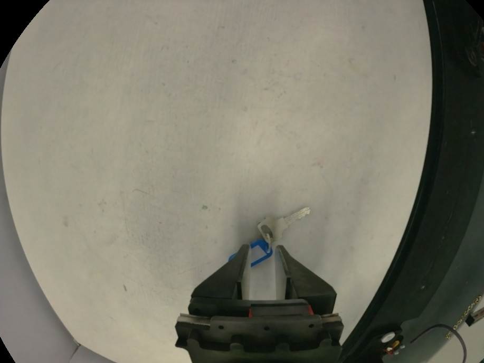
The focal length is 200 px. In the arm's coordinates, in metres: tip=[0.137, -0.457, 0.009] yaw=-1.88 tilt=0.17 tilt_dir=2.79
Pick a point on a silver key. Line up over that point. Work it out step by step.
Silver key: at (283, 224)
Where the gripper would land: (262, 248)
Error right in the picture ≈ 0.020 m
Error up in the picture ≈ 0.024 m
Picture right, in the arm's axes = (cos(yaw), sin(yaw)) = (cos(-1.88), sin(-1.88)) = (-0.304, -0.953)
Picture up, in the arm's axes = (-sin(yaw), cos(yaw)) = (0.953, -0.304)
Move = error right × picture right + error up × picture up = 0.020 × (-0.304, -0.953) + 0.024 × (0.953, -0.304) = (0.017, -0.026) m
Target = tip + move = (0.137, -0.457) + (0.017, -0.026) = (0.154, -0.483) m
Length of the move = √(0.017² + (-0.026)²) = 0.031 m
Lined up before the move (within 0.02 m)? 0.031 ≥ 0.02, so no
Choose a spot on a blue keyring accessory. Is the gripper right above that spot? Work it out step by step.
Blue keyring accessory: at (257, 246)
Where the gripper would land: (262, 248)
Error right in the picture ≈ -0.005 m
Error up in the picture ≈ 0.002 m
Picture right, in the arm's axes = (cos(yaw), sin(yaw)) = (cos(-1.88), sin(-1.88)) = (-0.304, -0.953)
Picture up, in the arm's axes = (-sin(yaw), cos(yaw)) = (0.953, -0.304)
Move = error right × picture right + error up × picture up = -0.005 × (-0.304, -0.953) + 0.002 × (0.953, -0.304) = (0.003, 0.004) m
Target = tip + move = (0.137, -0.457) + (0.003, 0.004) = (0.140, -0.453) m
Length of the move = √(0.003² + 0.004²) = 0.005 m
Lined up (within 0.02 m)? 0.005 < 0.02, so yes
